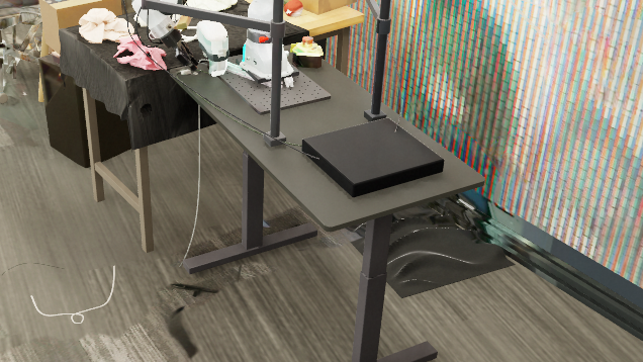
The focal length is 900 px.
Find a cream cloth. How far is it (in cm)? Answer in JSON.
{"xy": [104, 24], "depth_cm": 386.6}
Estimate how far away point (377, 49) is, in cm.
304.4
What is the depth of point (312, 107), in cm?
327.3
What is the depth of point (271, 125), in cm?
300.1
